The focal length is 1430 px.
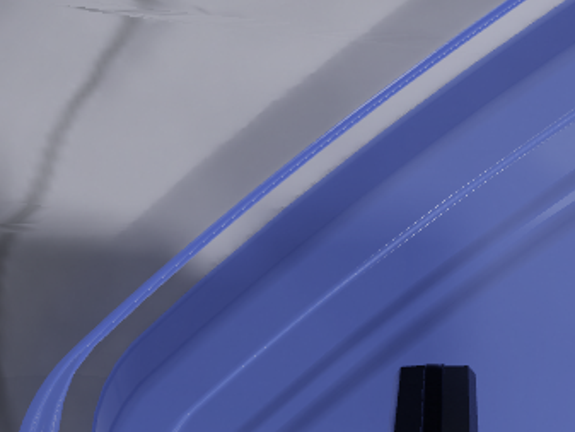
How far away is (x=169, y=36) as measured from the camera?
0.538ft

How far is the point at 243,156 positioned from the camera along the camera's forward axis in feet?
0.57

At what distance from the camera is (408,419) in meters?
0.17

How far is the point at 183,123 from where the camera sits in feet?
0.56

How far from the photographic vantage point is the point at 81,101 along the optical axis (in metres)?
0.17

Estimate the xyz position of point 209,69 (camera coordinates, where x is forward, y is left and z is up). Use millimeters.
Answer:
(167, 9, 17)

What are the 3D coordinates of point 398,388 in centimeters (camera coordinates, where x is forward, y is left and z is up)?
(17.6, -1.4, -2.1)

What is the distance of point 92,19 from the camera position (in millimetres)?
162

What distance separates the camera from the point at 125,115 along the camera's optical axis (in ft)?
0.56

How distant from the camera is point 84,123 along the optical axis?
0.558 feet

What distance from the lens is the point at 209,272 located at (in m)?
0.18
